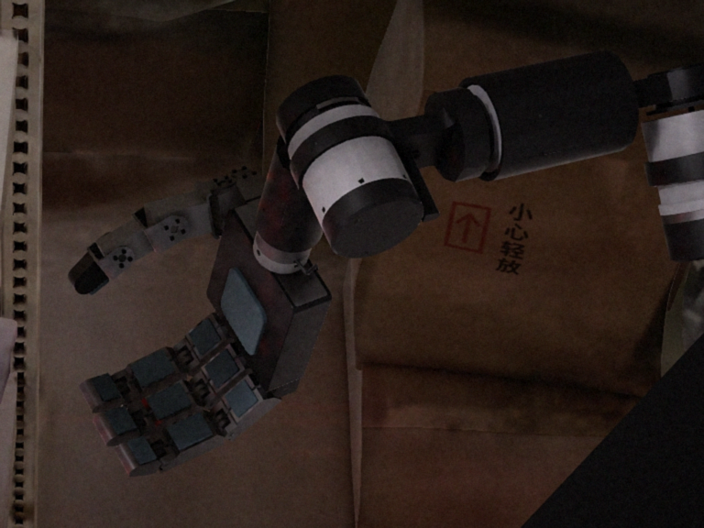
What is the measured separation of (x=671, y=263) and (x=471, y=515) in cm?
51.2

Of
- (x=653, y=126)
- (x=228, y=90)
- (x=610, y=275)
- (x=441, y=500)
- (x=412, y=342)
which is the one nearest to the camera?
(x=653, y=126)

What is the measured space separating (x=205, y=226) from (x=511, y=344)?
0.780 metres

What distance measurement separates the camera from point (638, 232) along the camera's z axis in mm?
1968

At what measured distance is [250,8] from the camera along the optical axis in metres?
2.455

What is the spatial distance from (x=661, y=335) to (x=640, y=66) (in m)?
0.334

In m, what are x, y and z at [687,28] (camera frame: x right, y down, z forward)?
(0.353, -0.248, 1.955)

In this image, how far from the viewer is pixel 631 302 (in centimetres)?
205.0

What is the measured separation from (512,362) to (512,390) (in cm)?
3.7

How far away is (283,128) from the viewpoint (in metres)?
1.232

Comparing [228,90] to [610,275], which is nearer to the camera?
[610,275]

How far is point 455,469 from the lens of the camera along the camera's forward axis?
2.234 meters

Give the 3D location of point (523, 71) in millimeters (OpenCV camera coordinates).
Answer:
(117, -130, 1259)

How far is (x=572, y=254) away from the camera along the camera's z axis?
199.4 cm

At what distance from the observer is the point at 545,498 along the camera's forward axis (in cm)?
230.6

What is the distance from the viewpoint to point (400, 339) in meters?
2.143

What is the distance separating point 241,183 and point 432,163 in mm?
208

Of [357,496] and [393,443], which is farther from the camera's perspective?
[357,496]

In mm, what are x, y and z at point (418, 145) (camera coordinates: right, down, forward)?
(44, -79, 1236)

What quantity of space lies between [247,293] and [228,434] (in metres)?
0.143

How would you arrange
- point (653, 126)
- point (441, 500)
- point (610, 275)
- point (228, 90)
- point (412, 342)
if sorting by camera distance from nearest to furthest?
point (653, 126) < point (610, 275) < point (412, 342) < point (441, 500) < point (228, 90)

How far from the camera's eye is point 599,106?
1257mm

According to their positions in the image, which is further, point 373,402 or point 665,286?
point 373,402
